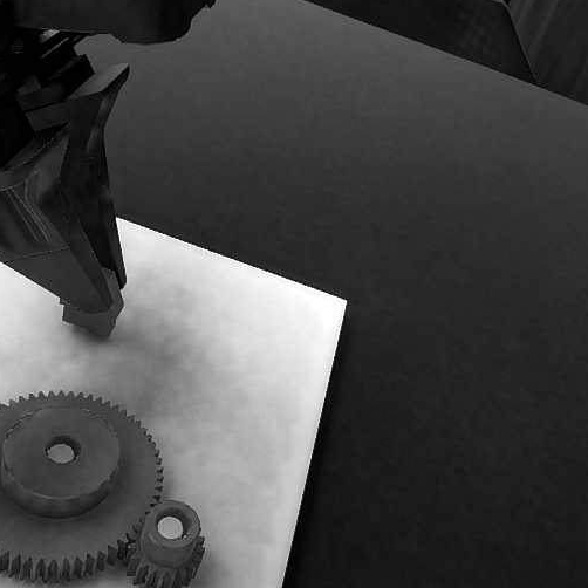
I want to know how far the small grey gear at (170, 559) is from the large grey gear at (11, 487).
The vector from the small grey gear at (170, 559) to the large grey gear at (11, 487) has a length of 5.0 centimeters.
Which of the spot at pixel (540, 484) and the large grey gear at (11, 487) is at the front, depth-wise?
The nearer to the camera, of the spot at pixel (540, 484) and the large grey gear at (11, 487), is the large grey gear at (11, 487).
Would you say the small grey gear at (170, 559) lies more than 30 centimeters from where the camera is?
no
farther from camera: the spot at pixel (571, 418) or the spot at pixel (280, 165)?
Of the spot at pixel (571, 418) and the spot at pixel (280, 165), the camera is farther from the spot at pixel (280, 165).
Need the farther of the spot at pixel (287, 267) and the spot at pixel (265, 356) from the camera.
In terms of distance to the camera, between the spot at pixel (287, 267) and the spot at pixel (265, 356) the larger belongs to the spot at pixel (287, 267).
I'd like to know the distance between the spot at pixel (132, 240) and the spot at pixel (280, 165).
In the real scene, the spot at pixel (132, 240) and the spot at pixel (280, 165) are separated by 13.3 centimeters, point to point.
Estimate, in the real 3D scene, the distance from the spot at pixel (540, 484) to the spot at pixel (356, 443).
The spot at pixel (540, 484) and the spot at pixel (356, 443) sit about 8.1 centimeters from each other.
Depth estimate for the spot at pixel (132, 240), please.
Measured from the camera, the spot at pixel (132, 240) is 32.5 centimeters away.
